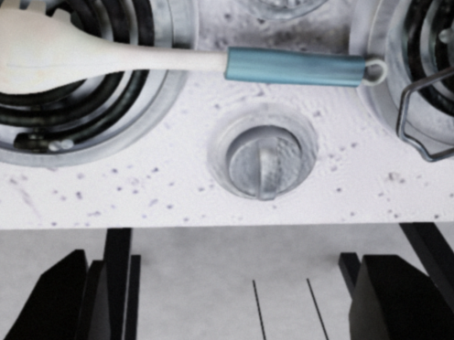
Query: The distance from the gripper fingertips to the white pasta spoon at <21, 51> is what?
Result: 11.4 cm.
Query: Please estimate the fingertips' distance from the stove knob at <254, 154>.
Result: 13.1 cm.
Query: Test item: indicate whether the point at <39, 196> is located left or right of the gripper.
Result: Left.
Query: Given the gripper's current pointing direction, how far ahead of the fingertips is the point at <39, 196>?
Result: 11.5 cm.
